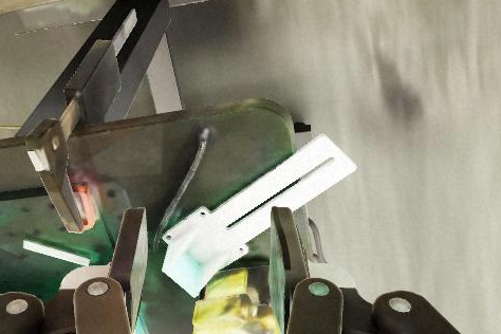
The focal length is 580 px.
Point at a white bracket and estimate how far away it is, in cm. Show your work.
Position in the image: (196, 253)
Endpoints: (168, 274), (333, 142)
Size in the image = sqrt((333 - 168)^2 + (274 - 142)^2) = 211 px
Real size ≈ 17.4 cm
Depth = focal length * real size / size in the image = 580 * 17.4 / 211 = 47.8 cm
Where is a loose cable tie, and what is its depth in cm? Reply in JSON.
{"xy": [155, 240], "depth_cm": 50.9}
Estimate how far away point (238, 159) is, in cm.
46.1
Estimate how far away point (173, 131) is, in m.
0.455
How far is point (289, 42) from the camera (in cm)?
126.0
